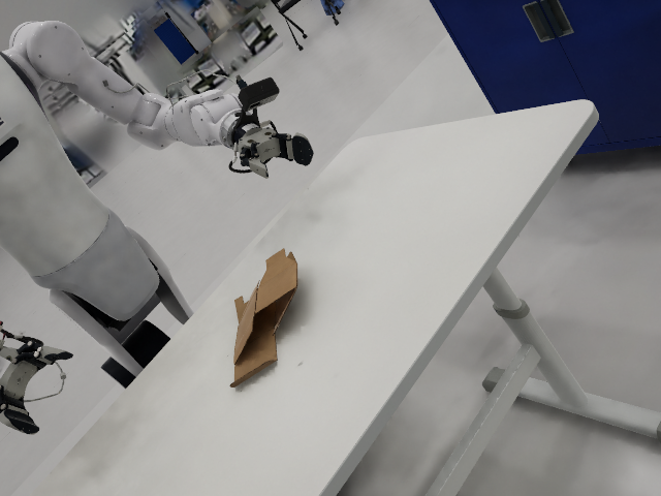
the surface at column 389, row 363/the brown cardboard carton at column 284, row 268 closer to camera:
the surface at column 389, row 363
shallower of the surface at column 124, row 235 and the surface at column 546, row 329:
the surface at column 124, row 235
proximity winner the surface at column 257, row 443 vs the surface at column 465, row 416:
the surface at column 257, row 443
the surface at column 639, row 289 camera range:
1.52 m
